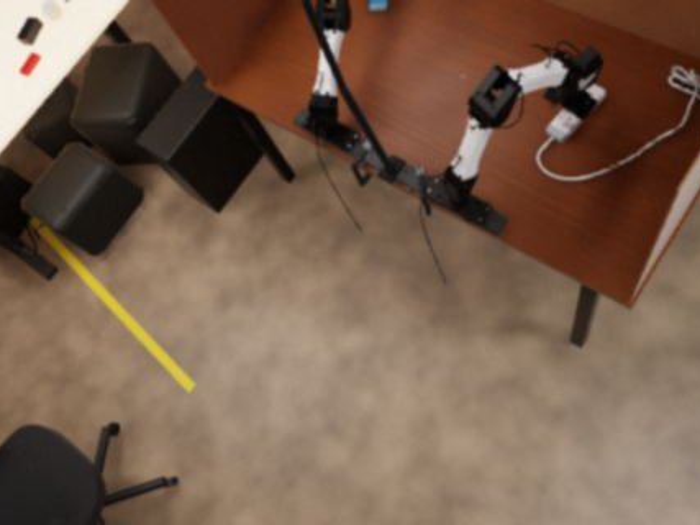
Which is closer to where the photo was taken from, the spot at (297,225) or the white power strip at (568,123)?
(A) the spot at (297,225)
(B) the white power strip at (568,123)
(B)
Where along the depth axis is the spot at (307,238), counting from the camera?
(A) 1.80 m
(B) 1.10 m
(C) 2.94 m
(C)
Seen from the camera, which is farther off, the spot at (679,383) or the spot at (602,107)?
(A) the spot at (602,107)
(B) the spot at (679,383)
(B)
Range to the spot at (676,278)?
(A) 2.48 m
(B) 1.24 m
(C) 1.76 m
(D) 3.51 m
(A)
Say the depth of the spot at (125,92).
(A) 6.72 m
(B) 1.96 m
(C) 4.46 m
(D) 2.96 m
(D)
